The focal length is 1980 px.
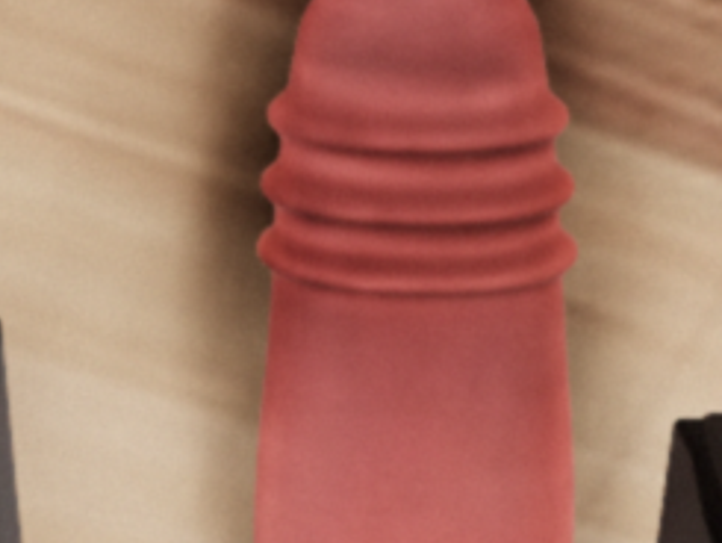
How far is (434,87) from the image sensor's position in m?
0.11

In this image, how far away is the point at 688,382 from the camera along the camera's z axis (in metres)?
0.14

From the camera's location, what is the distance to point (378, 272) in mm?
115

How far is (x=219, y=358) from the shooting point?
5.25 inches

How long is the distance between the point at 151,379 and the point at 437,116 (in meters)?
0.03

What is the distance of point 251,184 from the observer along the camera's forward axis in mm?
125

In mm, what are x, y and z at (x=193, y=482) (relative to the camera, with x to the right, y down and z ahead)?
(-12, 15, 140)

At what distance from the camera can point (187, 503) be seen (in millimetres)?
141

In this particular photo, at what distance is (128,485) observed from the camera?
0.458 feet

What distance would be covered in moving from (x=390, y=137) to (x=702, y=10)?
0.072ft

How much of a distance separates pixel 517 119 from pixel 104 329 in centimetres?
3.4

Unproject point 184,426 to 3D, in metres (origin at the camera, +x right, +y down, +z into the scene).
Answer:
(-0.012, 0.011, 0.137)

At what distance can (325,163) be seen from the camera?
0.374 feet

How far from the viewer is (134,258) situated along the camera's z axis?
0.421ft

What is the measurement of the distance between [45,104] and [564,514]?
0.137 ft

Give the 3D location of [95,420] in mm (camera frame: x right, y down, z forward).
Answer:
(-18, 10, 136)
